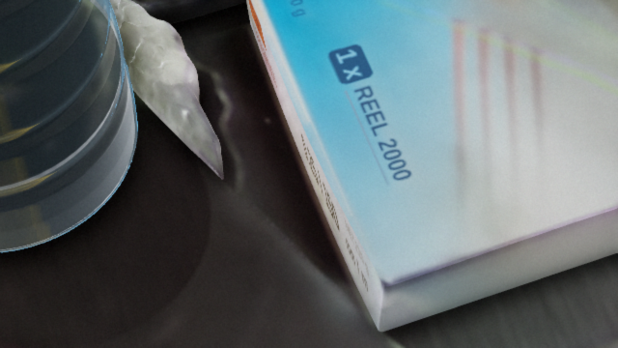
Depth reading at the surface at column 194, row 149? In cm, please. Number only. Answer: 68.6
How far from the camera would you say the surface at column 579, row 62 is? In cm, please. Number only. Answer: 67.4
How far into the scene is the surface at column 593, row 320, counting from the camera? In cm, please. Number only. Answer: 64.8
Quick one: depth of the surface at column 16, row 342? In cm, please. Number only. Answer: 65.7
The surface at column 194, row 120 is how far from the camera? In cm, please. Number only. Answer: 68.8
